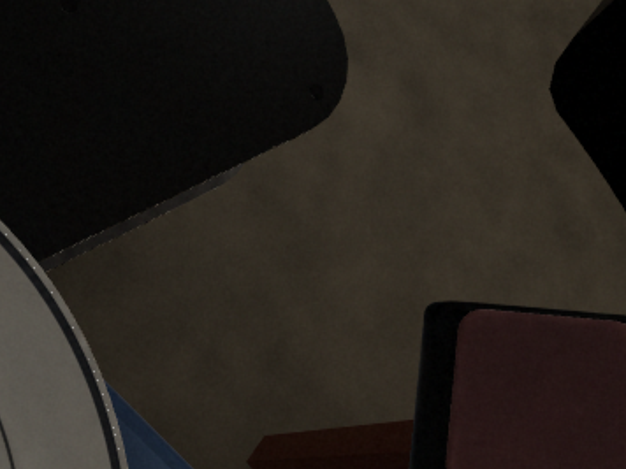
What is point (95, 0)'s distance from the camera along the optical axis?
2.066 feet

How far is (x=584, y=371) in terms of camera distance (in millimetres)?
114

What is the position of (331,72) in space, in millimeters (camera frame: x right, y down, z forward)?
(13, -124, 728)

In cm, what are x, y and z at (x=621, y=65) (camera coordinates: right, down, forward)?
(0.6, -0.3, 1.9)

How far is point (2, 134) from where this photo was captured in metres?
0.57

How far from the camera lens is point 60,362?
17.9 cm

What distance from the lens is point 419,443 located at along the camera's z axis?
0.12 m

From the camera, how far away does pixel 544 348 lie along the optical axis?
0.382 feet

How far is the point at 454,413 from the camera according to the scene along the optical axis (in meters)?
0.12

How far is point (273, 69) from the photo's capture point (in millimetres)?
699

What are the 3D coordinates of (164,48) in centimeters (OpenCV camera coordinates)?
(-10.4, -13.1, 65.1)

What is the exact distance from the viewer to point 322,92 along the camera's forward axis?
0.72m
